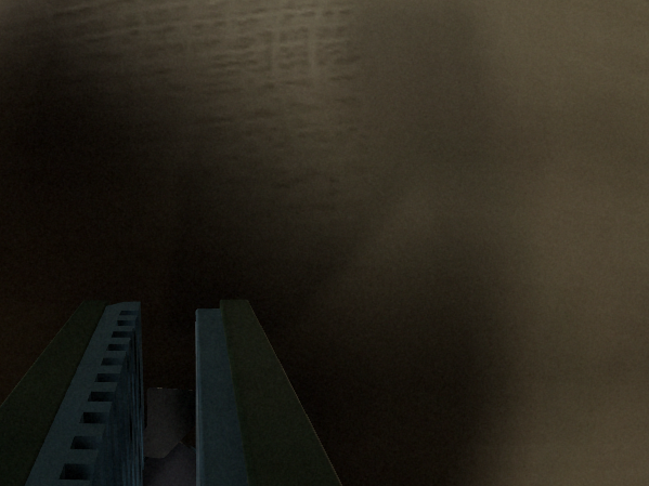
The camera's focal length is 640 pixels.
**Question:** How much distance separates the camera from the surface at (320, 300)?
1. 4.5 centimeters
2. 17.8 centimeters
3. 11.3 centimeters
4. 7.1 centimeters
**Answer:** 3

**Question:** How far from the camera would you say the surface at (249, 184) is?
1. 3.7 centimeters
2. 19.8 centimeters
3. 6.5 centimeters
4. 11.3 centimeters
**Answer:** 4

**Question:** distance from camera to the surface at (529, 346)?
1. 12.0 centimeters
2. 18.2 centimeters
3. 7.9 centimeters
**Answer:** 1

